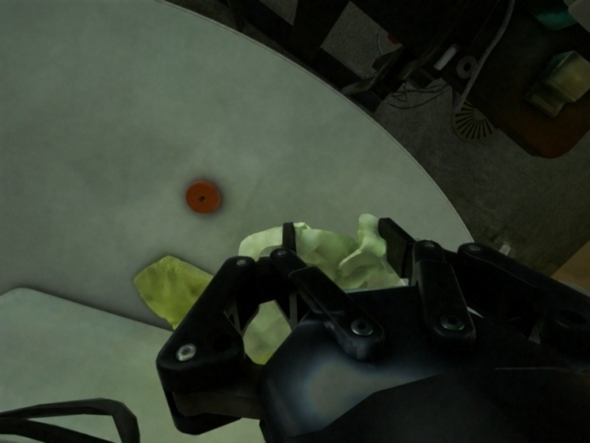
Operator: depth from camera for the washer at pixel x=464, y=60
Robot: ~25.0 centimeters
Operator: Is the point at x=325, y=401 farther from the camera than the orange disc at pixel x=197, y=201? (yes/no)
Robot: no
Operator: What's the depth to the point at x=566, y=311?
Robot: ~8.1 centimeters
Operator: Depth reading at the point at x=441, y=271?
Robot: ~9.7 centimeters
